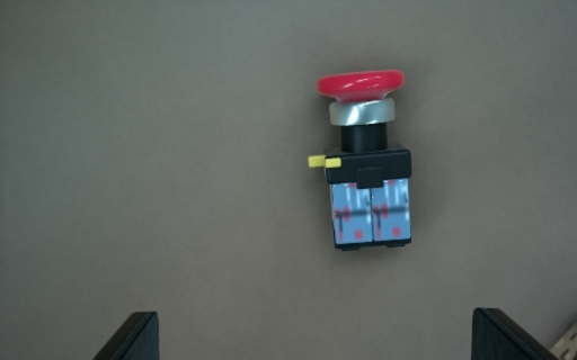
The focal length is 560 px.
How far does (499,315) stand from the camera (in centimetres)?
12.7

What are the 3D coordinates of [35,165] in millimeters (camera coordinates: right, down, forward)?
(-131, -7, 291)

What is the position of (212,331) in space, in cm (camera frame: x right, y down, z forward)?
(-4.0, 8.0, 29.8)

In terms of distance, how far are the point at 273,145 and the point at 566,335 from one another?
0.583 ft

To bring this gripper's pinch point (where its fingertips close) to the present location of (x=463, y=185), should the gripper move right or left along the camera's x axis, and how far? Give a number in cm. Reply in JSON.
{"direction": "right", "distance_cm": 8.2}

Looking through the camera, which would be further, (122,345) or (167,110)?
(167,110)

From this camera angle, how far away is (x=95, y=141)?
11.38 inches

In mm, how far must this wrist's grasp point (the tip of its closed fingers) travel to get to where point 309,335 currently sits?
156

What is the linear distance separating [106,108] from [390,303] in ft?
0.580

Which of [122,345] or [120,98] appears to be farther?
[120,98]

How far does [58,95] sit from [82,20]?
3.9 centimetres

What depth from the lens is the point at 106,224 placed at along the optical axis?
29.3 cm

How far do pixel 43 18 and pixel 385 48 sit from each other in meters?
0.172

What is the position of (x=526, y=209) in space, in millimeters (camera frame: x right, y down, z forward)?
(120, 15, 285)

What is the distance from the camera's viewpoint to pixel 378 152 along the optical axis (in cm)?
25.3

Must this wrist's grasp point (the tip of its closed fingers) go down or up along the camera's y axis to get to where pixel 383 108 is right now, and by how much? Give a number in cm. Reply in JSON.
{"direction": "up", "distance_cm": 7.2}

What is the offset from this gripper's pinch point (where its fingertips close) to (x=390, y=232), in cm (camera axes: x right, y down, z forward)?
(4.0, -1.7, 11.3)

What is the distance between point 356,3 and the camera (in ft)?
0.911

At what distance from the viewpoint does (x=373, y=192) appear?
256 millimetres

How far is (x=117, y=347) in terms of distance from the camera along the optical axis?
0.363 feet

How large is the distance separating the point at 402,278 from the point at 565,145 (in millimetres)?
105

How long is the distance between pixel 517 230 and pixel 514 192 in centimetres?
1.9

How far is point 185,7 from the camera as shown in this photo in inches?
11.04

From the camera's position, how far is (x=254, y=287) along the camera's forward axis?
0.294m

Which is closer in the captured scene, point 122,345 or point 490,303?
point 122,345
